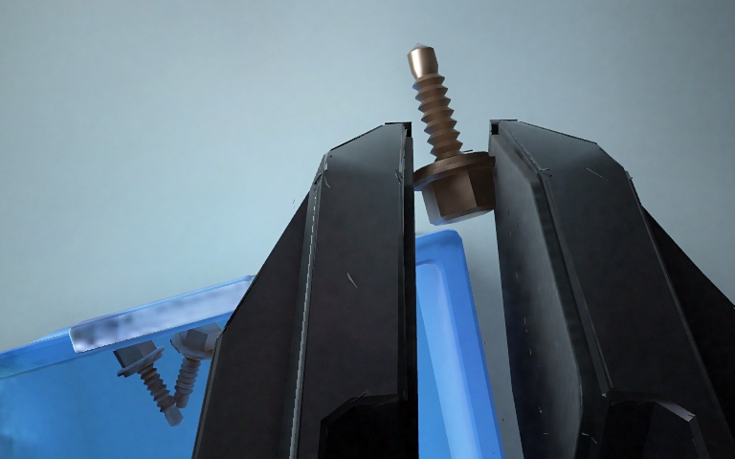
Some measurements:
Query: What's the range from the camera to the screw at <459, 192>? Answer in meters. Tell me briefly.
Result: The screw at <459, 192> has a depth from the camera of 0.098 meters.
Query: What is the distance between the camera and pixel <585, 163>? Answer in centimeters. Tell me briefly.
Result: The distance between the lens and pixel <585, 163> is 7.8 centimeters.
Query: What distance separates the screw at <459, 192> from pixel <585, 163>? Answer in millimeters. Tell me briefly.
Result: Straight-line distance, the screw at <459, 192> to pixel <585, 163>: 22 millimeters.
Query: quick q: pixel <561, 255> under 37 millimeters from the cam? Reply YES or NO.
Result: NO.
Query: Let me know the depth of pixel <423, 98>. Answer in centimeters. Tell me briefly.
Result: Seen from the camera, pixel <423, 98> lies at a depth of 10.2 centimeters.
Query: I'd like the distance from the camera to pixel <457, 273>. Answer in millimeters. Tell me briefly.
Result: From the lens, pixel <457, 273> is about 136 millimeters away.
